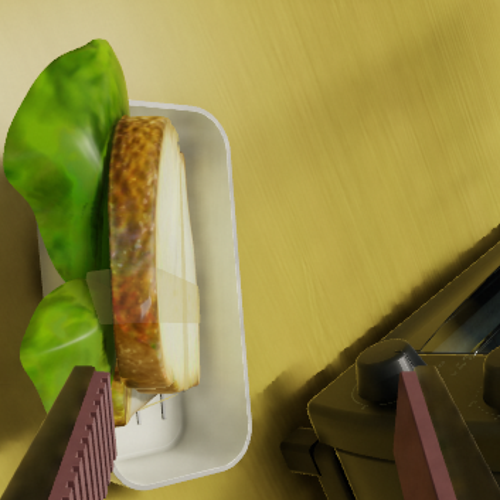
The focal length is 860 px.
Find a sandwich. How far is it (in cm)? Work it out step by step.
Pixel: (95, 201)
Edges: (84, 45), (118, 427)
Size in the image = √((118 - 84)² + (427 - 45)²) = 384 px
Real size ≈ 12.3 cm
Depth = focal length · real size / size in the image = 860 · 12.3 / 384 = 27.5 cm
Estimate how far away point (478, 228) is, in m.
0.581
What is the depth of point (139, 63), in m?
0.406
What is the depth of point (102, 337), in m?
0.272
